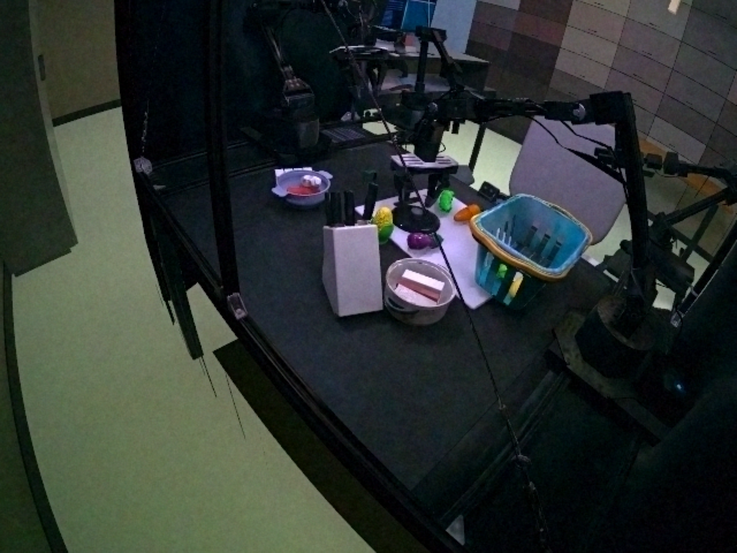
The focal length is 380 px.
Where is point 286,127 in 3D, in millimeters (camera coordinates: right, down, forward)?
(-219, -398, 947)

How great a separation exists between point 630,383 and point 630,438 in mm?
95

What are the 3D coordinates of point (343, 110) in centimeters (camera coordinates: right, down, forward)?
(-9.0, -60.5, 129.2)

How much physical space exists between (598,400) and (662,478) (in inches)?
8.90

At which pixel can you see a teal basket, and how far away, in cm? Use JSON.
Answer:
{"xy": [514, 259], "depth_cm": 56.3}

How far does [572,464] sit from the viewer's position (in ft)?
1.47

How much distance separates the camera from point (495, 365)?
572 millimetres

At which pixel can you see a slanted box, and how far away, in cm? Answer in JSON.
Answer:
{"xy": [342, 278], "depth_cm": 57.1}

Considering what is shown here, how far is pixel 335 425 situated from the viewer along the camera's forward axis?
45.1cm

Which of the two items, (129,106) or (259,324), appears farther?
(129,106)

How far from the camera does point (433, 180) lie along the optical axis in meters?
0.82

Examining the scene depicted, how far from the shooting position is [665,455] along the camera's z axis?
34.2 cm

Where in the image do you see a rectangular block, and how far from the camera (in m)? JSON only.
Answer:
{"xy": [408, 277], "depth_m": 0.642}

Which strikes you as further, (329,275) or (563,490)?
(329,275)

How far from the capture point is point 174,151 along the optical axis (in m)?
0.95

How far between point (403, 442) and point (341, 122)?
3.654 ft

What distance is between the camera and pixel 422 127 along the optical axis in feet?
2.30

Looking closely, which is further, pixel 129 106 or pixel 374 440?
pixel 129 106

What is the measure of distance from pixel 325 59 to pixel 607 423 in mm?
1220

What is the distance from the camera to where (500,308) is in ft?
2.22
